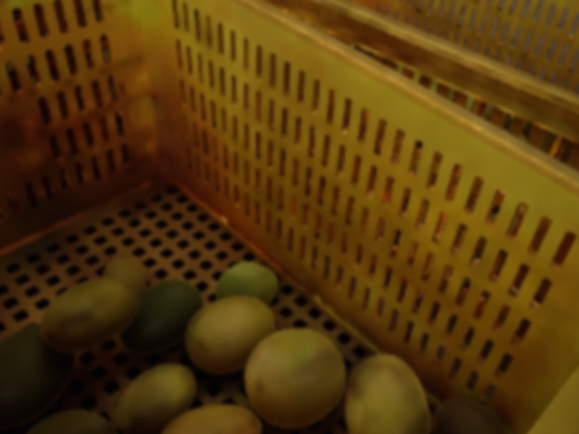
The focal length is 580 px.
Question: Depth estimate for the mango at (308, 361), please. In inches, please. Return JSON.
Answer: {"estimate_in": 16.5}

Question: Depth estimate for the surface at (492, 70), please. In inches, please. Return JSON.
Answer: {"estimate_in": 15.2}

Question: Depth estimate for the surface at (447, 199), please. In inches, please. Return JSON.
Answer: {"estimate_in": 14.7}

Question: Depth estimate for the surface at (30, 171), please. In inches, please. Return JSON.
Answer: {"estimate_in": 21.8}

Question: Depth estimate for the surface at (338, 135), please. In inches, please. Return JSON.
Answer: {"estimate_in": 16.8}

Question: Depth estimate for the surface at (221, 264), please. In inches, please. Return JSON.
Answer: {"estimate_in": 22.7}

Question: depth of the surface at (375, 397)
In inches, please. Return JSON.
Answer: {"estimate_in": 16.5}

